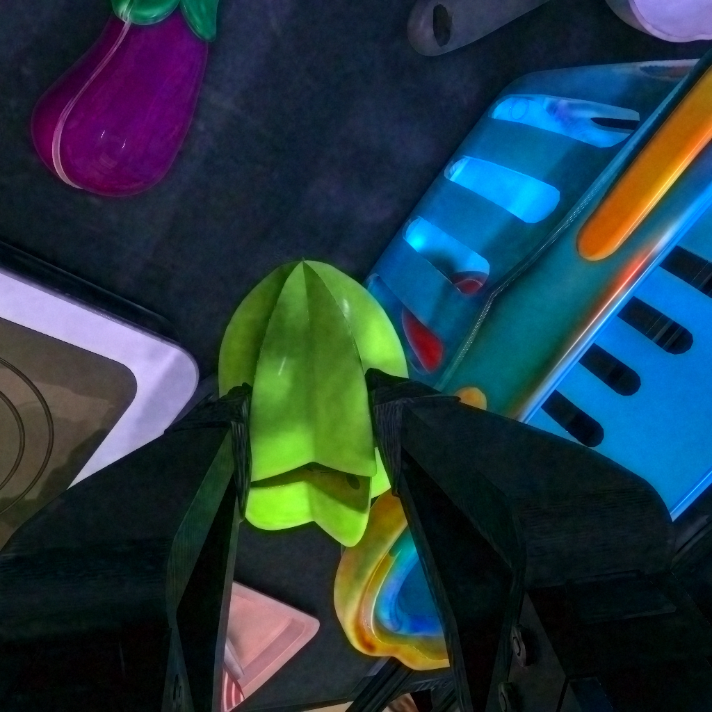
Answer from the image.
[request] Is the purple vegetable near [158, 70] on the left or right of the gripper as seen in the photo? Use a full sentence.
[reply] The lateral correction needed for the purple vegetable near [158, 70] is to the left.
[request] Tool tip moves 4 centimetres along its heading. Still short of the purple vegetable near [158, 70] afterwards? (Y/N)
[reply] Y.
